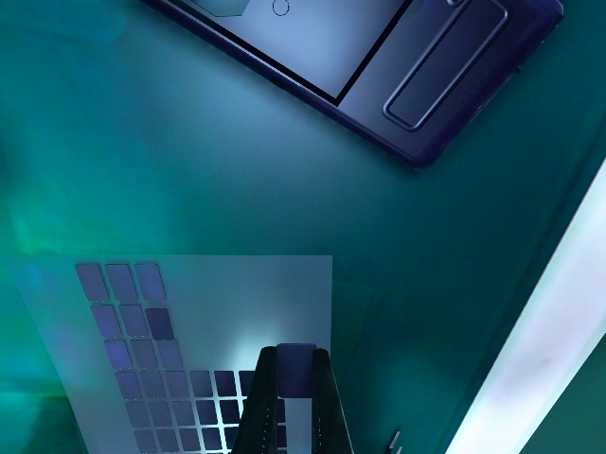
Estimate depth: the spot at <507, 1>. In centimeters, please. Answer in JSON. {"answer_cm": 11}
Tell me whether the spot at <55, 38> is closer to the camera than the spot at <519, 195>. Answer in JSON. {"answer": true}
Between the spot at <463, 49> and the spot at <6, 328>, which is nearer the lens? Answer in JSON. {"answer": "spot at <463, 49>"}
